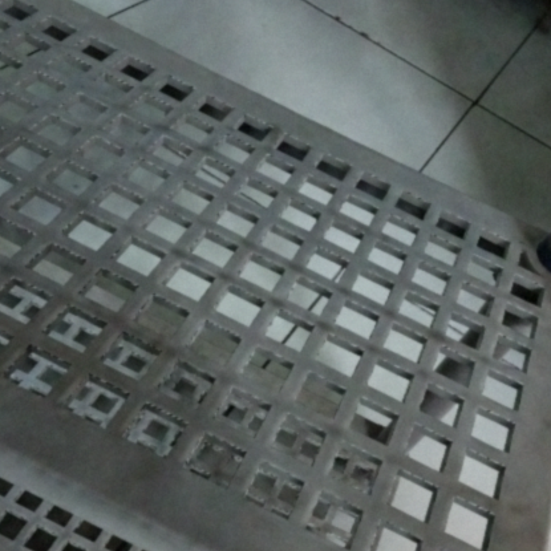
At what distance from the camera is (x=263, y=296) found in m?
0.219

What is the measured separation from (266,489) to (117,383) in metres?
0.276

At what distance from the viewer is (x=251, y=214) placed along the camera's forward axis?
247mm

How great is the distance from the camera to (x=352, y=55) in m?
0.861

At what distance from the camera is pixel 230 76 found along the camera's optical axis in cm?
75.6

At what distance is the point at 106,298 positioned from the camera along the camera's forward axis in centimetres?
45.9

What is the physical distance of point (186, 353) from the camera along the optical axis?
19.6 cm

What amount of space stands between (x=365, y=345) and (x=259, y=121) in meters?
0.127

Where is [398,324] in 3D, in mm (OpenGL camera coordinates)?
(47, -20, -223)

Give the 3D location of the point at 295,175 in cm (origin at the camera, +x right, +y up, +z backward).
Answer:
(1.0, 4.0, -26.8)

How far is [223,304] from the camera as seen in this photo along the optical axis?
20.91 inches

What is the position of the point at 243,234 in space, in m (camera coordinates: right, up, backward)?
(-0.029, 0.034, -0.593)

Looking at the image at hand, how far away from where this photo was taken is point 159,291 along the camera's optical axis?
21.1cm

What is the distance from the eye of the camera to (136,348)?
1.425 feet

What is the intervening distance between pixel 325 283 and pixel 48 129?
1.573ft
